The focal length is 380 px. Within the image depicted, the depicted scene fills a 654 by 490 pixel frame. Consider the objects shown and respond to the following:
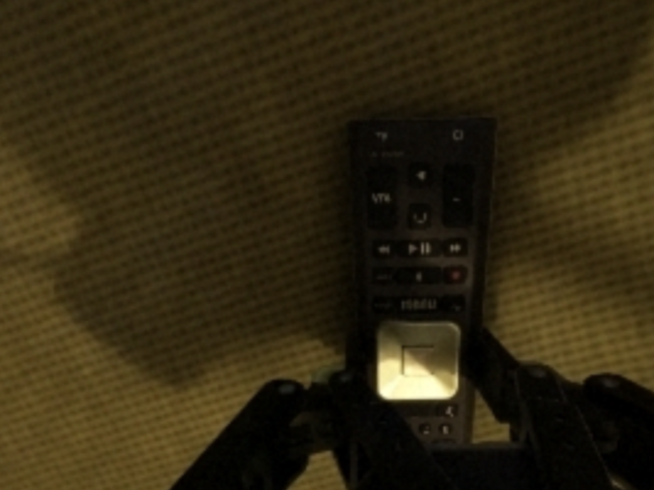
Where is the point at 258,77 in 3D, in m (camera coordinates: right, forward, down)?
(-0.026, 0.155, -0.064)

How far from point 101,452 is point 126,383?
0.148 ft

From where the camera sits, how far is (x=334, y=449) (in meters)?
0.11

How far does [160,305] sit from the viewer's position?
17.6cm

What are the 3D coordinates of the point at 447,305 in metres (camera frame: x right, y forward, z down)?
(0.047, 0.143, 0.025)

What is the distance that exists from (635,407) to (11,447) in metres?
0.28

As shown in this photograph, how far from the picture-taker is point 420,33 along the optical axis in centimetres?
14.9

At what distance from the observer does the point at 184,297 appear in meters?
0.17

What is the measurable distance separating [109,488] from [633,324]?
279 millimetres

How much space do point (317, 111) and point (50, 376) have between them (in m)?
0.18

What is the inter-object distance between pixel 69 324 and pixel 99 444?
0.07m

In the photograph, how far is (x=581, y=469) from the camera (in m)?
0.07

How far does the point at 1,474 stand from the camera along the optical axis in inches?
7.85

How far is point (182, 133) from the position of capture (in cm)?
16.1

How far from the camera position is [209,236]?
0.17 metres

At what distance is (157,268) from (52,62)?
0.288 feet

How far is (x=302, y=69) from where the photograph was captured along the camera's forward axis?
154mm

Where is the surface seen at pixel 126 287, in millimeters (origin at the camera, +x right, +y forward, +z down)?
(-91, 175, 21)
